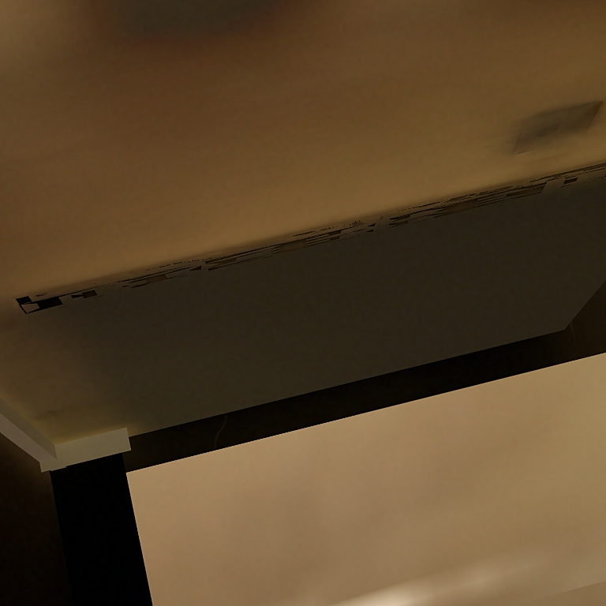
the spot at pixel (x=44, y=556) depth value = 2.00 meters
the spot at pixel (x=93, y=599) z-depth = 2.17 meters
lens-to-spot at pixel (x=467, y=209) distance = 1.50 meters
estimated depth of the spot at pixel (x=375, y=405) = 2.30 meters
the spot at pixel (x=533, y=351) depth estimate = 2.34 meters
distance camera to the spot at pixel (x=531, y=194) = 1.51 meters
